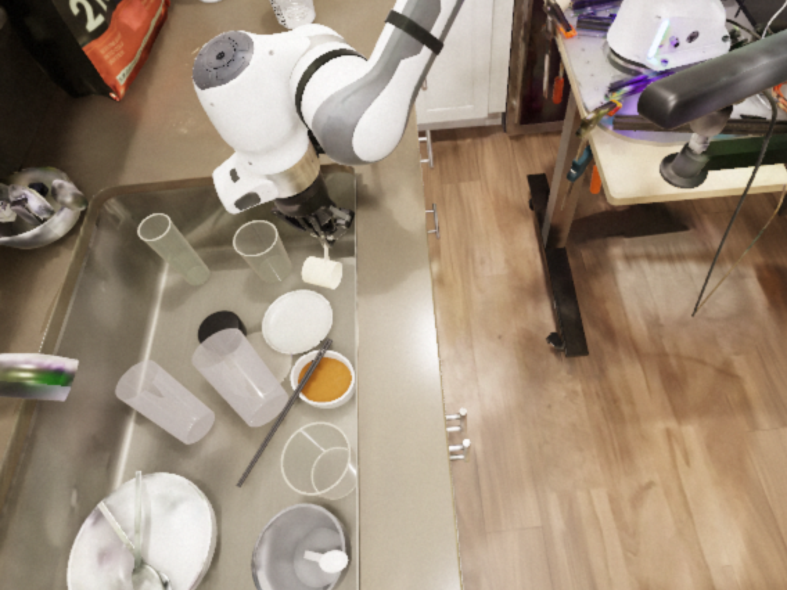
What size is the translucent container at (183, 421) along its longest edge (centimetres)? Tell me briefly.
14.7 cm.
Pick the nearer of the spoon at (142, 575) and the tumbler at (166, 244). Tell me briefly.
Pretty sure it's the spoon.
